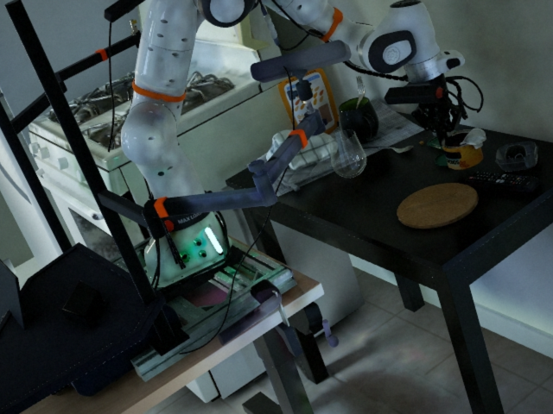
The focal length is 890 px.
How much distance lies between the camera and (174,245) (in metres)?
1.958

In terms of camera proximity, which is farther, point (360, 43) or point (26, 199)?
point (26, 199)

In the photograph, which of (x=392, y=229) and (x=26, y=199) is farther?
(x=26, y=199)

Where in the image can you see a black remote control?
[483, 181]

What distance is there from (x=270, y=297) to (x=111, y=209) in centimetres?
39.8

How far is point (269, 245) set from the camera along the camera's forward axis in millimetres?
2582

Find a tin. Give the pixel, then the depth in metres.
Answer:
(460, 153), 2.042 metres

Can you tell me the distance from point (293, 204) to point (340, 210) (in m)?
0.156

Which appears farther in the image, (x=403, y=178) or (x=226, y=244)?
(x=403, y=178)

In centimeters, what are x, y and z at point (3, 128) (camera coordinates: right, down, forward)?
(-64.3, -18.6, 209.3)

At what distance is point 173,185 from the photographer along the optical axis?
193.5 centimetres

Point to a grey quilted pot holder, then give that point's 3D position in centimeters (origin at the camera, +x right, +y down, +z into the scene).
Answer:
(298,176), at (5.8, -8.1, 235.7)

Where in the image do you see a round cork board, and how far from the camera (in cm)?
[442,210], 196.0 cm

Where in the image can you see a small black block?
(85,307)

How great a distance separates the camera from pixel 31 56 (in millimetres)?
1537

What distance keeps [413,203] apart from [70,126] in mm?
823

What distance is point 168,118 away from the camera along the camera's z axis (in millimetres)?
1878

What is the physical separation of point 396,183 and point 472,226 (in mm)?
328

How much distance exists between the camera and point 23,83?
10.182ft

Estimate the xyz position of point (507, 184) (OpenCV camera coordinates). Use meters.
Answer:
(0.507, -0.050, 1.950)

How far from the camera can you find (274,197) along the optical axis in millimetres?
1393

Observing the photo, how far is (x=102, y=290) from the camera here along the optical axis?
1876mm
